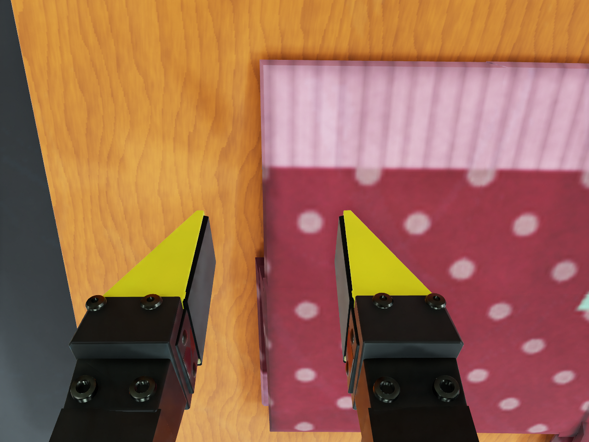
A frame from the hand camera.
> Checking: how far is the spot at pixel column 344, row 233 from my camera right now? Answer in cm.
12.5 centimeters.
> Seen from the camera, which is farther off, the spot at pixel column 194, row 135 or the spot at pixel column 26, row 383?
The spot at pixel column 26, row 383.
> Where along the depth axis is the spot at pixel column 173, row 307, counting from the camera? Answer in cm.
10.1 centimeters.
